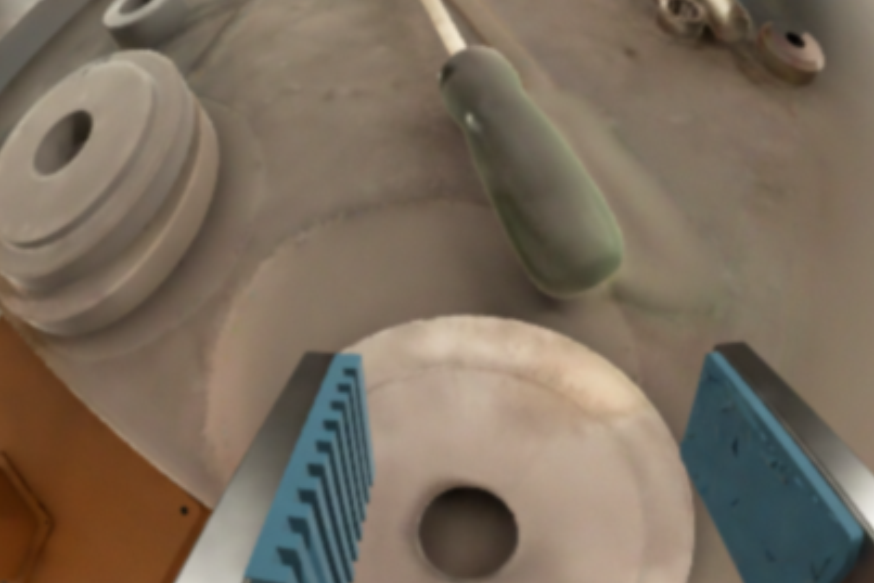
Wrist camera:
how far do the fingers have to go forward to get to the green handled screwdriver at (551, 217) 47 millimeters
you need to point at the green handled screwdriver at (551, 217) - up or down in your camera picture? up
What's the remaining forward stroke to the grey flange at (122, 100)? 81 millimeters
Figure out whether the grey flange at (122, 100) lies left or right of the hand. left
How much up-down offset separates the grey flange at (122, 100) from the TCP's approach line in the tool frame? 52 millimeters up
